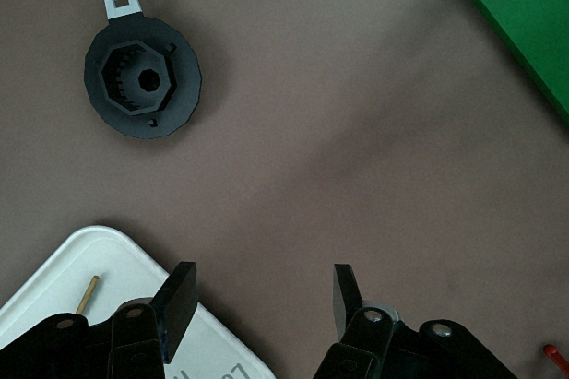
1. Along the line the hand is pointing, how far ahead of the fingertips does the black round insert at (123, 89) lie? Tell me briefly.
Estimated 114 mm.
2. Determine whether the black round insert at (123, 89) is positioned to the right of the gripper in the frame.
No.
3. How big is the gap between the gripper tips and pixel (243, 367)? Tell me briefly.
Around 193 mm to pixel (243, 367).
4. How far ahead of the fingertips, along the approach axis, is pixel (372, 100)? Tell me briefly.
Around 127 mm forward.
5. How much should the hand move up or down, in its own frame, to line up with the black round insert at (123, 89)? Answer in a sentence.
It's 84 mm up.
6. Aligning with pixel (372, 100). Lateral correction? Vertical correction? Reply in plain English.
70 mm to the right and 77 mm up, then it's aligned.
7. how far do the fingers have to go forward to get to pixel (51, 214)
Tell me briefly.
Estimated 134 mm.
8. Give the horizontal offset in the image from the fingertips to pixel (51, 214). Tell me briefly.
Roughly 186 mm to the left.
